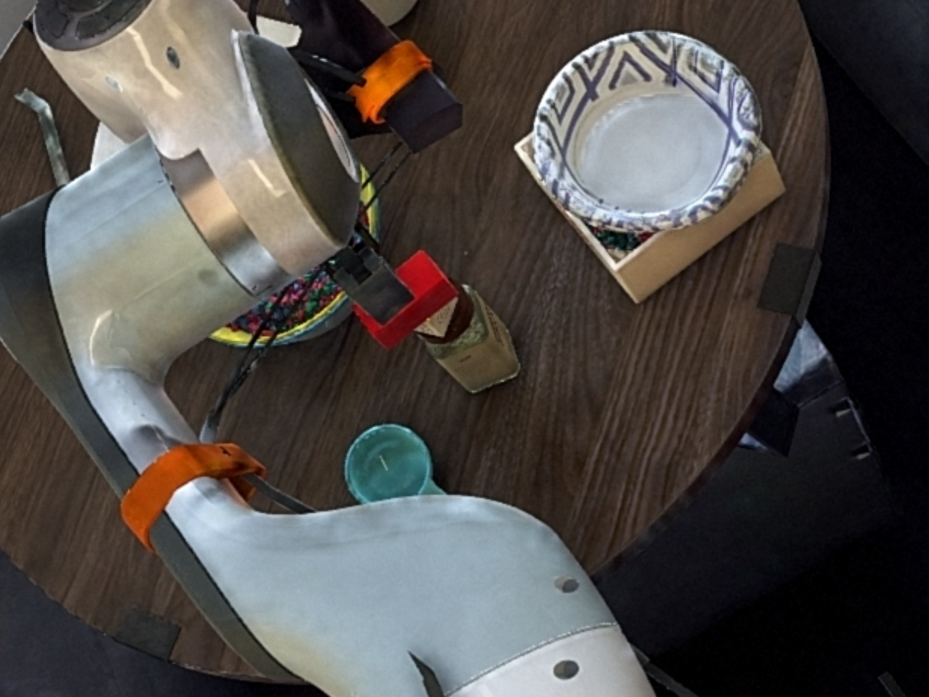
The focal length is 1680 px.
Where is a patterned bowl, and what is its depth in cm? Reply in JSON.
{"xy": [653, 119], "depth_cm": 117.9}
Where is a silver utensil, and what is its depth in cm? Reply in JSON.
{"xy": [45, 116], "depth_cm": 148.0}
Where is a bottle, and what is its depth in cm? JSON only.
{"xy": [487, 367], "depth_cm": 118.6}
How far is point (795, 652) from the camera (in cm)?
205.8
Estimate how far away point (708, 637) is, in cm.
210.7
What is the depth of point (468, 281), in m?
1.256
